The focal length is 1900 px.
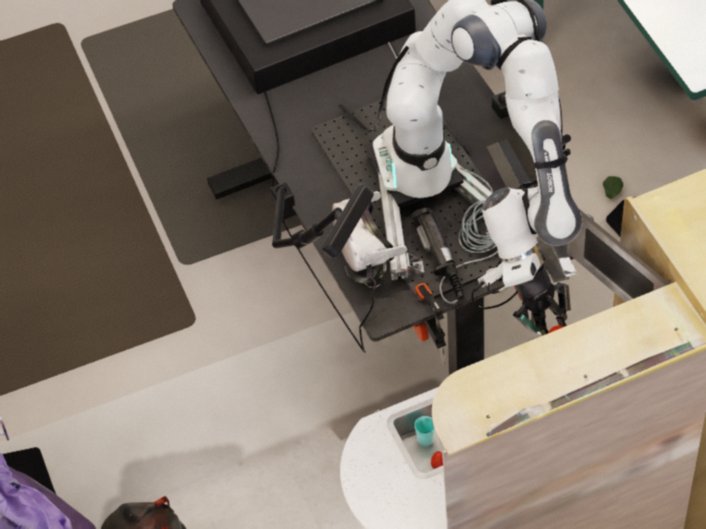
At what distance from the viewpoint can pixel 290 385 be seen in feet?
16.730

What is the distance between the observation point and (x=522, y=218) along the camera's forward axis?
4.016 m

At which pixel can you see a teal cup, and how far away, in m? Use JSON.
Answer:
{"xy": [425, 430], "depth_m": 4.406}

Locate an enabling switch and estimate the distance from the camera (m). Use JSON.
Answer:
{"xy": [429, 221], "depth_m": 4.455}

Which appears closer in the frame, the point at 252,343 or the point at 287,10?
the point at 287,10

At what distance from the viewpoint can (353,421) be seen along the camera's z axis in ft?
16.480

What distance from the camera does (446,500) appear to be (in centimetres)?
398.1

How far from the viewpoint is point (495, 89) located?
18.654 feet

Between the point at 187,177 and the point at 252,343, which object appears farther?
the point at 187,177

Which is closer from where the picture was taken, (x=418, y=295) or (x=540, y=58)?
(x=540, y=58)

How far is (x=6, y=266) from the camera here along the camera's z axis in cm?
538.0

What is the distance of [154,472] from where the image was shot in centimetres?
496.0

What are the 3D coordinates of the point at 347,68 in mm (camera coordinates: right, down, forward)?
(-13, -499, 4836)

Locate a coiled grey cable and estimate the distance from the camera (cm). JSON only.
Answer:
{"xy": [489, 244], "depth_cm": 441.5}

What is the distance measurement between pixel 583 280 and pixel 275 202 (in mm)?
1090

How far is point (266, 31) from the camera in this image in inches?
188.37

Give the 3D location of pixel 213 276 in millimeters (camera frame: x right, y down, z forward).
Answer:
(-390, 35, 5326)

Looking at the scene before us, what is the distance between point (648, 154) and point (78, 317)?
1697 mm

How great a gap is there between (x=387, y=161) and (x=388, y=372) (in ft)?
2.711

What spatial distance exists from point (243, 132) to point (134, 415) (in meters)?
1.006
